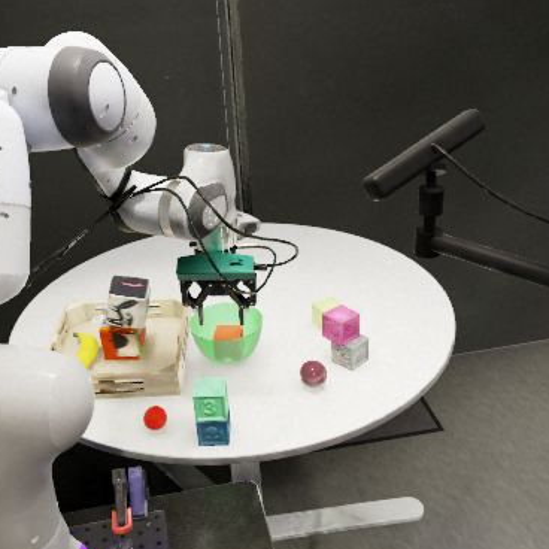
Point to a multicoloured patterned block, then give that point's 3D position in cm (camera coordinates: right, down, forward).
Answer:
[112,349], at (-33.2, 15.5, 145.3)

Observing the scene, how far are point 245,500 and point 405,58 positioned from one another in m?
1.514

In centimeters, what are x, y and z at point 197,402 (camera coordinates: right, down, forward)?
(-12.9, 21.5, 118.9)

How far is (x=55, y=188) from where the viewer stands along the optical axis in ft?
6.854

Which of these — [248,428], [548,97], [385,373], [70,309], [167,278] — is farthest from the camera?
[548,97]

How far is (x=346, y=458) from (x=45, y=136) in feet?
5.664

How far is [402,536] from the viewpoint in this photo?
6.433 ft

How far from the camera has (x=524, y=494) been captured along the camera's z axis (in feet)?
6.833

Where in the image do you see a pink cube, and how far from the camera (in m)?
[340,317], 1.394 m

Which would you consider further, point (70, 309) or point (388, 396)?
point (70, 309)

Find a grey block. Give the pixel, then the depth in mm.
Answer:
[351,360], 1403 mm

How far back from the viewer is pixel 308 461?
2240 mm

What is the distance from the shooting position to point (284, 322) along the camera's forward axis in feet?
5.198

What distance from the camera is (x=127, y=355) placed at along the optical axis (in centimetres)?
145.9

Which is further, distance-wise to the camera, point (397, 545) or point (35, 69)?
point (397, 545)

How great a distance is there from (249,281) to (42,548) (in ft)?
2.070

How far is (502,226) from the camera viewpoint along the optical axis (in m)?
2.486

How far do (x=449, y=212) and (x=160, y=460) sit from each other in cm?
152.5

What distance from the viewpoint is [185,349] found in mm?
1482

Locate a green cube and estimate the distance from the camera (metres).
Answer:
(214, 388), 1.203 metres

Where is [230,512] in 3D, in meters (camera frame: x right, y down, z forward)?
(-0.066, 0.356, 1.051)
